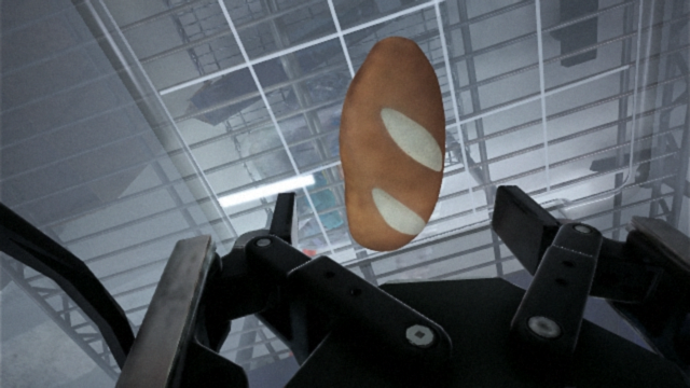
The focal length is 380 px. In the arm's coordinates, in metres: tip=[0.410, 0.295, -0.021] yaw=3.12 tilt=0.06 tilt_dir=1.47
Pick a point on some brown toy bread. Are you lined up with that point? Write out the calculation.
Brown toy bread: pixel (412, 156)
Going straight down, the gripper lands at: (379, 157)
Error right in the picture: about 0.018 m
Error up in the picture: about 0.001 m
Picture right, in the arm's axes = (cos(yaw), sin(yaw)) = (cos(3.12), sin(3.12)) = (-1.000, 0.022)
Picture up, in the arm's axes = (-sin(yaw), cos(yaw)) = (-0.022, -1.000)
Move = error right * picture right + error up * picture up = 0.018 * (-1.000, 0.022) + 0.001 * (-0.022, -1.000) = (-0.018, -0.001) m
Goal = tip + move = (0.410, 0.295) + (-0.018, -0.001) = (0.392, 0.294) m
Distance to move = sqrt((-0.018)^2 + (-0.001)^2) = 0.018 m
Lined up (within 0.02 m)? 0.018 < 0.02, so yes
